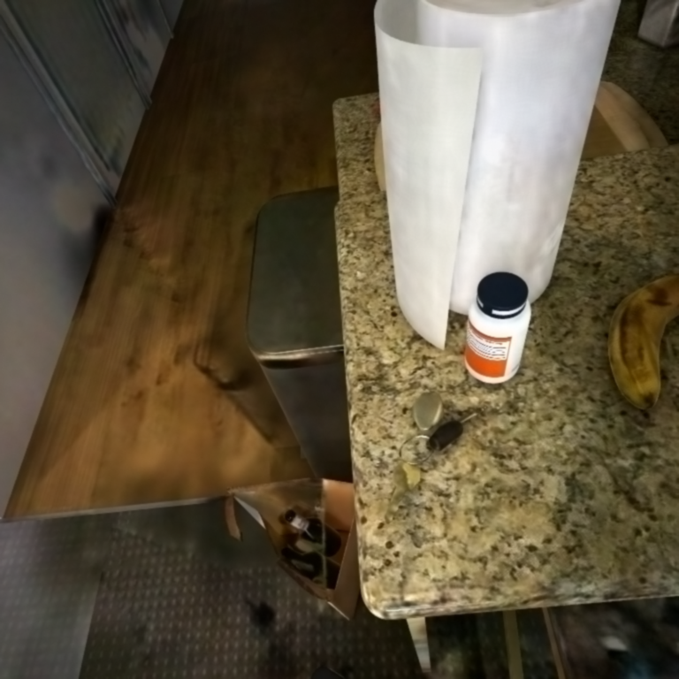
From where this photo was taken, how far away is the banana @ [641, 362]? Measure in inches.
16.8 inches
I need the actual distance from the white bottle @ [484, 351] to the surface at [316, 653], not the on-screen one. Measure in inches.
42.7 inches
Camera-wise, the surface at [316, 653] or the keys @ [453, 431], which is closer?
the keys @ [453, 431]
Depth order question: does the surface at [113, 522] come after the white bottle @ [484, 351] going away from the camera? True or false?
true
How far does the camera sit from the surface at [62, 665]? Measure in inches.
50.3 inches
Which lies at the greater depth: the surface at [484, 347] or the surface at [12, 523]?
the surface at [12, 523]
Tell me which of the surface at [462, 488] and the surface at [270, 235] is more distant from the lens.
the surface at [270, 235]
